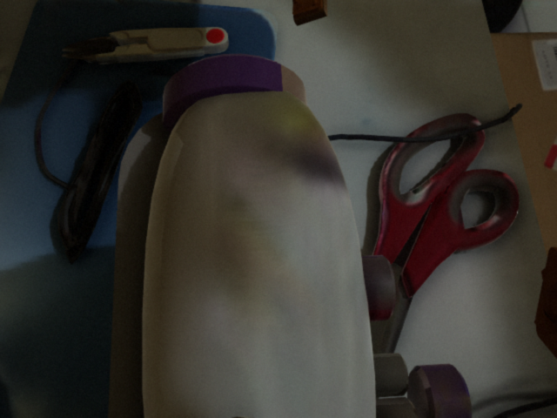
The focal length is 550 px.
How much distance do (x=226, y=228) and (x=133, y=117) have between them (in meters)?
0.241

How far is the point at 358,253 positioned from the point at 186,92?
6.9 centimetres

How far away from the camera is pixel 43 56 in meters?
0.389

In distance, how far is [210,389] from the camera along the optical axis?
122 mm

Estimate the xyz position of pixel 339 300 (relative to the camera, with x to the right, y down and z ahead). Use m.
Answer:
(0.015, 0.022, 0.134)

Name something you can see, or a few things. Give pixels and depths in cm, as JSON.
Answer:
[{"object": "black bundled cable", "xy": [71, 208], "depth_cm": 33.3}, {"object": "red handled scissors", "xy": [439, 187], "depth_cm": 34.4}, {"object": "dark grey cord", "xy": [479, 127], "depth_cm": 35.3}, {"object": "white thread snips", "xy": [164, 39], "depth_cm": 38.2}]

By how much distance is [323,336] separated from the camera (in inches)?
5.06

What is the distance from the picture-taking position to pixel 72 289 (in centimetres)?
32.9

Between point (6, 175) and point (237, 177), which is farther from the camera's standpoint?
point (6, 175)

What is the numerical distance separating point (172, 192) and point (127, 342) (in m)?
0.046

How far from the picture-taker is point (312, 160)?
0.148 meters

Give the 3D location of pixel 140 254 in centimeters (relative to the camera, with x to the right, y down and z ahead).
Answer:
(-4.1, 1.4, 16.4)

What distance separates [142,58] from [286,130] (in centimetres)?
26.5

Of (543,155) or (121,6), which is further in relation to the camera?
(543,155)

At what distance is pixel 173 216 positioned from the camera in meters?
0.141

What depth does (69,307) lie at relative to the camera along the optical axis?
32.5 centimetres

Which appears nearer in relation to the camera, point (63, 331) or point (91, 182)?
point (63, 331)

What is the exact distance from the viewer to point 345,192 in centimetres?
15.4
